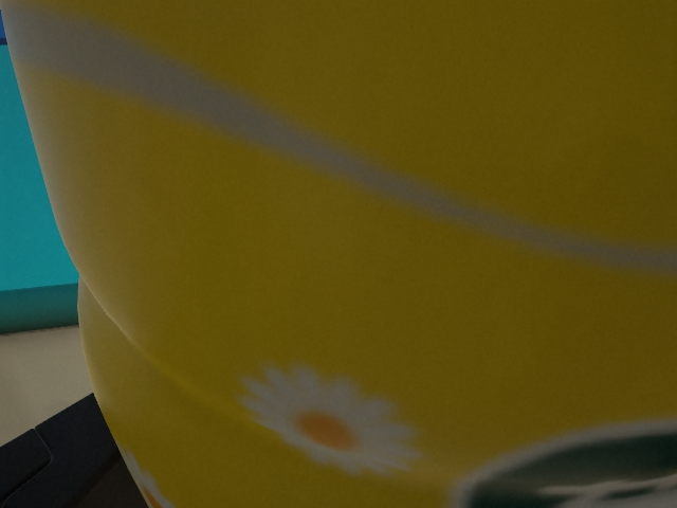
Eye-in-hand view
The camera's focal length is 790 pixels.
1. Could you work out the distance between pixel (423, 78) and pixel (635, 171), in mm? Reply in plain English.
A straight line from pixel (423, 78) to pixel (635, 171) would be 8mm long.
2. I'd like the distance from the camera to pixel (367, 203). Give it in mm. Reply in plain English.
The depth at pixel (367, 203) is 30mm.
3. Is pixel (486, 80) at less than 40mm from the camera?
Yes
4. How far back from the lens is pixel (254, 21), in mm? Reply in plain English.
The picture puts pixel (254, 21) at a depth of 28mm.
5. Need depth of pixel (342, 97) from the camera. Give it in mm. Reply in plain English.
The picture puts pixel (342, 97) at a depth of 28mm.
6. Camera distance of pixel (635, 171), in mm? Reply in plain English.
Pixel (635, 171) is at a depth of 27mm.
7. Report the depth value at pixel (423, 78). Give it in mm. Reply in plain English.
The estimated depth of pixel (423, 78) from the camera is 27mm.
